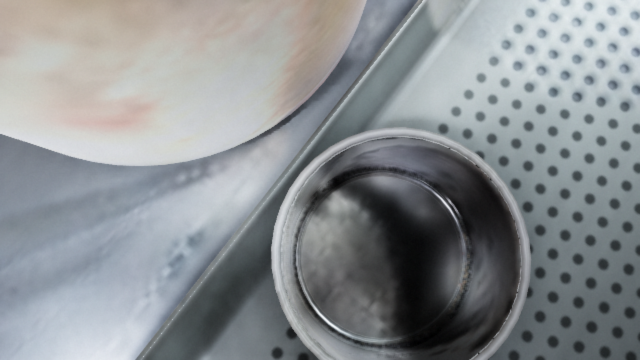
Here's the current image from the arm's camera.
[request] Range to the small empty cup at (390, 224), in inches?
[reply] 4.1 in.
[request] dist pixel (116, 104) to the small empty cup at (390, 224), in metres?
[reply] 0.063 m.
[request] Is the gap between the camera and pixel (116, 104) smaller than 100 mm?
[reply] Yes.
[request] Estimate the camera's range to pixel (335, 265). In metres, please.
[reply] 0.104 m.
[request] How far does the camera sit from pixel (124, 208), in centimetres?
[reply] 10.8 cm.
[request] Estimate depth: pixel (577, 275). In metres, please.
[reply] 0.106 m.
